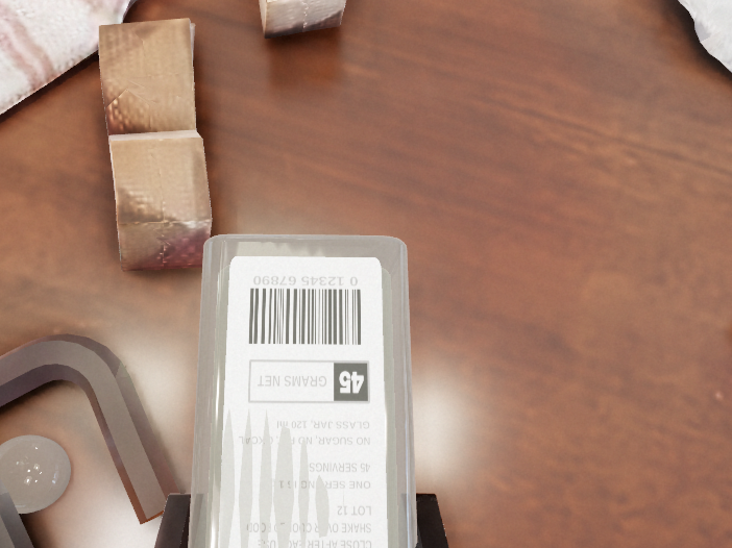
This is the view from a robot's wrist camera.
In gripper coordinates, how is the translucent disc at (34, 466) offset from the fingertips, in millimeters? Format: JSON Positive means right and up and forward.
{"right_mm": -60, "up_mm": 0, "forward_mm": 16}
